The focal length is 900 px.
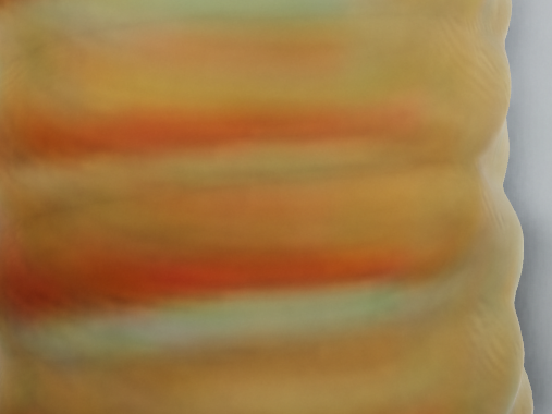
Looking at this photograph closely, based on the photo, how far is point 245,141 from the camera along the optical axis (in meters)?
0.087

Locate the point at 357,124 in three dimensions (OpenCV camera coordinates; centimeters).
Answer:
(0.8, -0.8, 8.8)

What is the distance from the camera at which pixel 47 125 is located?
91mm

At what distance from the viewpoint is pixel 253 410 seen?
8.6 centimetres

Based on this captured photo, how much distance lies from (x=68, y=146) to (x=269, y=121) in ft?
0.065

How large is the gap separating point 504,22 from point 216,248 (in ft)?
0.154

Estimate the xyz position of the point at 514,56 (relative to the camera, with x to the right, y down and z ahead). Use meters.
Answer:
(0.033, -0.021, 0.126)

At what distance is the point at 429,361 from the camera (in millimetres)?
89

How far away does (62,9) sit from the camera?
9.2cm

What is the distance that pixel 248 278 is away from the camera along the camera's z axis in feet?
0.284

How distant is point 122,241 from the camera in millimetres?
88

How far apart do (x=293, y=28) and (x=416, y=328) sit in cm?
3.2

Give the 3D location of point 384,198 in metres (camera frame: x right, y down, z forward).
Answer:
(0.011, -0.001, 0.089)

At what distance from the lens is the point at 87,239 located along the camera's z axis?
3.52 inches

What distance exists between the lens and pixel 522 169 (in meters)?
0.125
